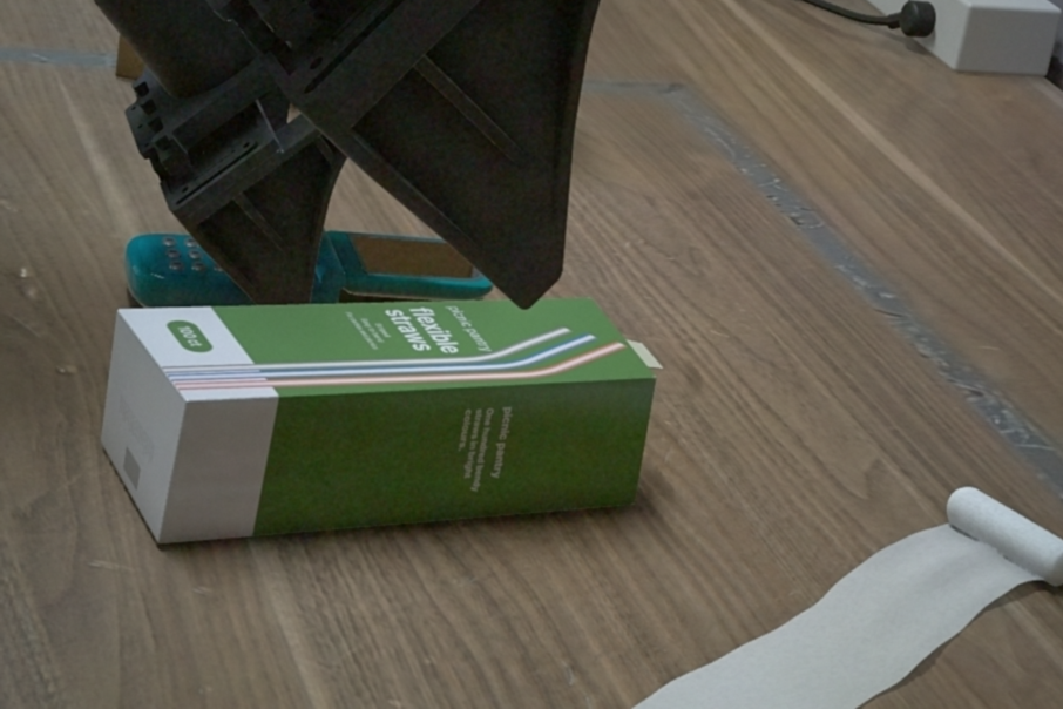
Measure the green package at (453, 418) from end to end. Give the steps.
True size: about 20.2 cm
Endpoints: (102, 427), (649, 413)
Apparent size = sqrt((649 - 102)^2 + (427 - 413)^2) = 547 px
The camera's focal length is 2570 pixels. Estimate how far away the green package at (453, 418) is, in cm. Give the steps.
Depth = focal length * true size / apparent size = 2570 * 20.2 / 547 = 94.9 cm
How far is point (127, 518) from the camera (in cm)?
91.3
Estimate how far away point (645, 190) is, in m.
1.302
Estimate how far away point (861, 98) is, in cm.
150.2
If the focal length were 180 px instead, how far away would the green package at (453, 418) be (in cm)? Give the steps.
Depth = focal length * true size / apparent size = 180 * 20.2 / 547 = 6.6 cm
